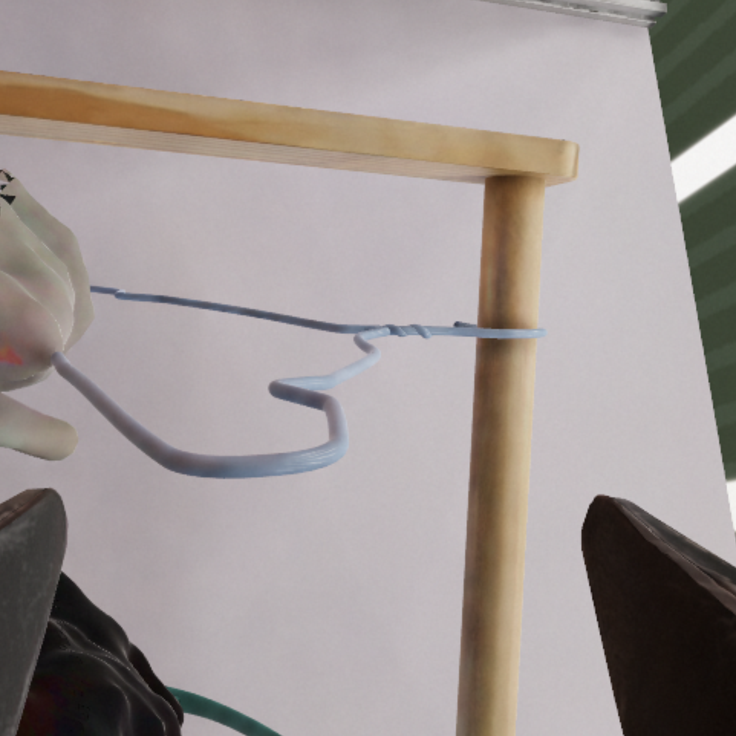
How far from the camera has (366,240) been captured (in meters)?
0.766

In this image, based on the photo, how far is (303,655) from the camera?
2.173 ft

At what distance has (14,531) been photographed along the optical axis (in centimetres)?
12.6

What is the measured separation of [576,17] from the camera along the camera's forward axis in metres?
0.908

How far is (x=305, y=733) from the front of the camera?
0.649 m

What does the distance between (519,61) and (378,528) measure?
0.481m

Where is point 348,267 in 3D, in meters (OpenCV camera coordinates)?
(-0.017, -0.086, 0.754)

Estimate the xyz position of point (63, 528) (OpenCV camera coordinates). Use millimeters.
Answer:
(-50, 27, 148)

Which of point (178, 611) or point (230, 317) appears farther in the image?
point (230, 317)

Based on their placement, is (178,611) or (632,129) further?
(632,129)

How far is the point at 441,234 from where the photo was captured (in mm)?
791

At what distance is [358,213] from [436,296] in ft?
0.325

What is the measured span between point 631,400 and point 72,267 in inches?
23.32

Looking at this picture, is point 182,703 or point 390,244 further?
point 390,244

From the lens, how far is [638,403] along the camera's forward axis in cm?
80.9

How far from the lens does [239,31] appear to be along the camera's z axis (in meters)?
0.781

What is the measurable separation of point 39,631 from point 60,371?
0.108 metres

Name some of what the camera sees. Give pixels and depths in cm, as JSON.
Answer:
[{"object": "teal hanger", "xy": [199, 703], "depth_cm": 51.6}, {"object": "wooden clothes rack", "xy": [138, 117], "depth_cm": 33.6}, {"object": "blue hanger", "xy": [216, 465], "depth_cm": 15.5}]
